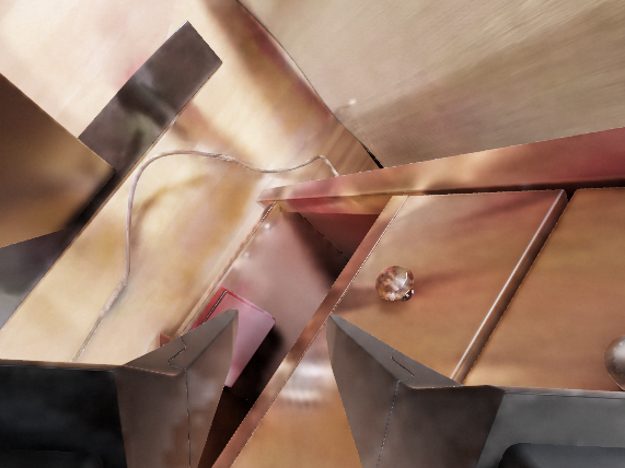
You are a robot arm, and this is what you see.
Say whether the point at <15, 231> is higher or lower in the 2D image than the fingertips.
Higher.

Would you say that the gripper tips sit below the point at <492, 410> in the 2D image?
No.

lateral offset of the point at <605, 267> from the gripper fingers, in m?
0.147 m right.

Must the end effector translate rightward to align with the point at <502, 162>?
Yes.

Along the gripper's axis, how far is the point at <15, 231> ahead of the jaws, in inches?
4.3 in.

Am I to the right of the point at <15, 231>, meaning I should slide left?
Yes.

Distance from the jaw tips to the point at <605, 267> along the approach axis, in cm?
0.9 cm.

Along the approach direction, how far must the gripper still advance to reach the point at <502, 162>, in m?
0.090 m.

